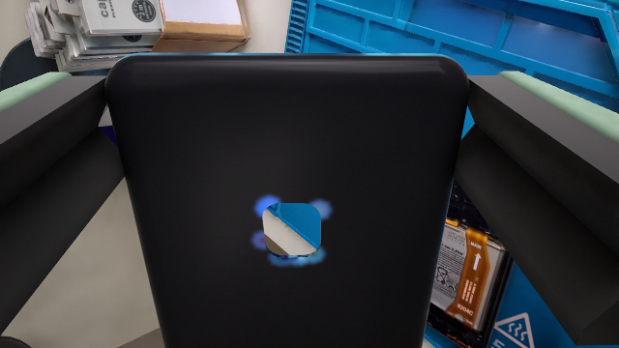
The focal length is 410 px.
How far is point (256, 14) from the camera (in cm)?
47.5
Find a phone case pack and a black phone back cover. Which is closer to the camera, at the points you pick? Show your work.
Phone case pack: at (75, 49), depth ~ 40.9 cm
Black phone back cover: at (218, 141), depth ~ 8.2 cm
Comparison: 8.2 < 40.9
Closer: black phone back cover
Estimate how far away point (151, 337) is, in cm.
140.0
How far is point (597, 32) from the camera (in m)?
0.24
